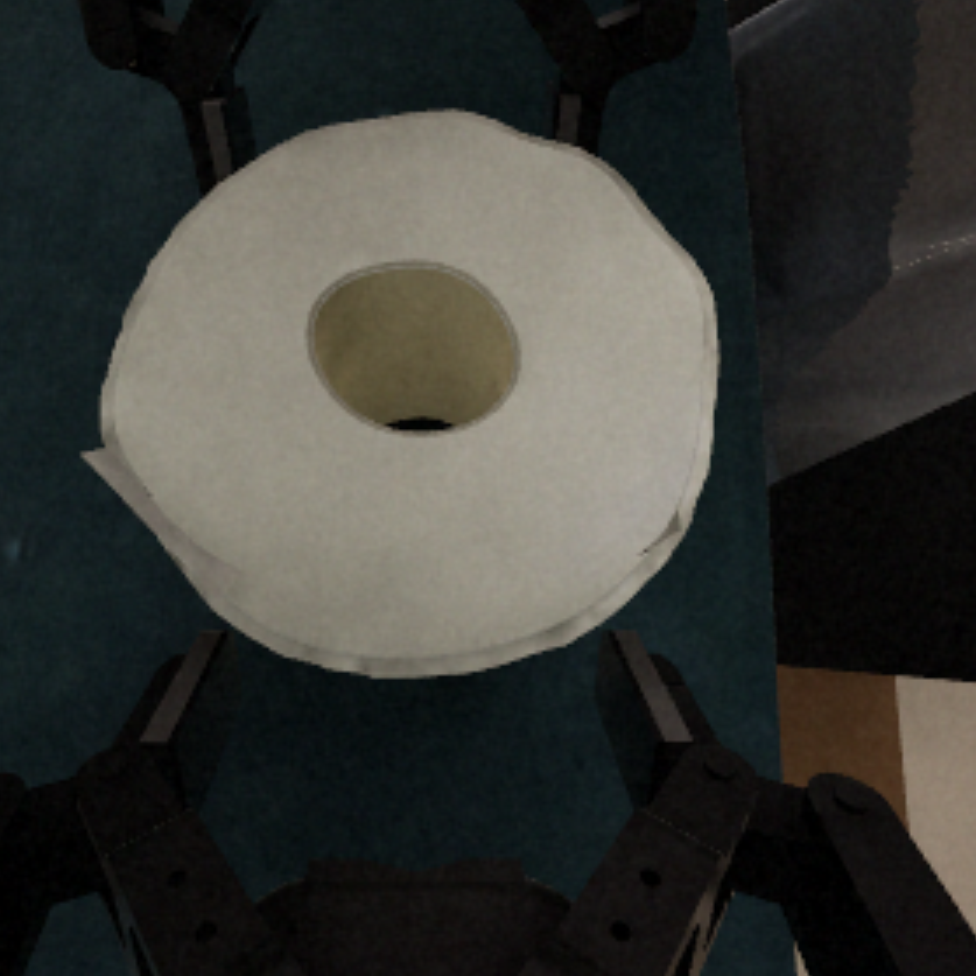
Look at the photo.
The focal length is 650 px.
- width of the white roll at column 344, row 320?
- 125 mm
